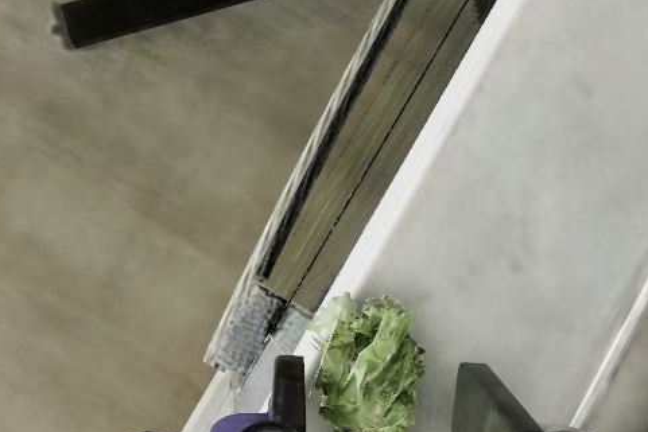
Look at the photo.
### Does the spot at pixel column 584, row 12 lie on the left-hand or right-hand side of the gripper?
right

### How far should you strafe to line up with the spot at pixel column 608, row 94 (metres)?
right by 0.071

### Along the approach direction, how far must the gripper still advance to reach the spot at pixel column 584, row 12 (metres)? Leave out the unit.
0.049

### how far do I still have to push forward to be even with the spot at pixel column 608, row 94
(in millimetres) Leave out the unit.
42

